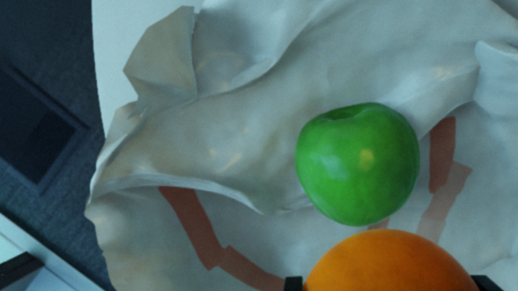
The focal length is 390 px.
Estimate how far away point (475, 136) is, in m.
0.270
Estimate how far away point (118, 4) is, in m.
0.279
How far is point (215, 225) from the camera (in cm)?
29.1
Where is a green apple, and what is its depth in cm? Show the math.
Pixel: (362, 146)
Opposite edges: (298, 179), (420, 152)
Size in the image = √((420 - 298)² + (179 - 152)²) = 125 px
Physical size ≈ 7.3 cm
Distance = focal length · physical size / size in the image = 390 · 7.3 / 125 = 22.8 cm
